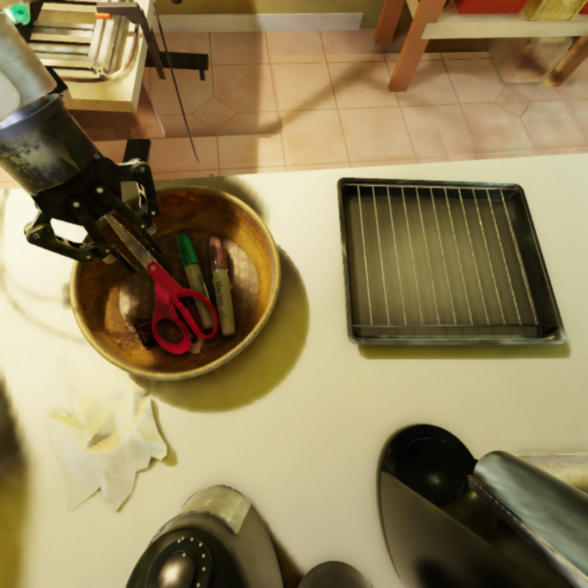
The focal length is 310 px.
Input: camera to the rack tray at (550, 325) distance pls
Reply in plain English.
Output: 417 millimetres, roughly.
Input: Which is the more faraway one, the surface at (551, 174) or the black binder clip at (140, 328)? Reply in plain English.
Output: I'd go with the surface at (551, 174).
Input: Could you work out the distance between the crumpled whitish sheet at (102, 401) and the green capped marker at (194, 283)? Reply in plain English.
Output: They're about 175 millimetres apart.
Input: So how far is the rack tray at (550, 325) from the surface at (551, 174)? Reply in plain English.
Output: They're about 292 millimetres apart.
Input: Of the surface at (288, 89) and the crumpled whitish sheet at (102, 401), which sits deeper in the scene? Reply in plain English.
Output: I think the surface at (288, 89).
